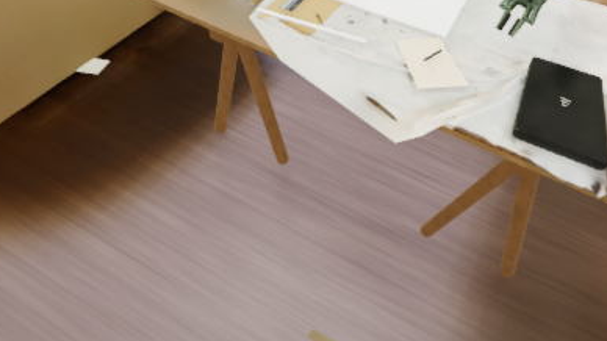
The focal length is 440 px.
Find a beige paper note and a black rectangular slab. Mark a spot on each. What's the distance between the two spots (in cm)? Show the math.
Beige paper note: at (435, 72), depth ~ 123.4 cm
Black rectangular slab: at (556, 124), depth ~ 111.1 cm
Difference in the image plane ~ 32.0 cm
Depth difference = 123.4 - 111.1 = 12.3 cm
Distance = sqrt(difference in the image plane**2 + depth difference**2) = sqrt(32.0**2 + 12.3**2) = 34.3 cm
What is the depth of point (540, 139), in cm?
107.5
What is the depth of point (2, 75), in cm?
182.1
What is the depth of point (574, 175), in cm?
105.3
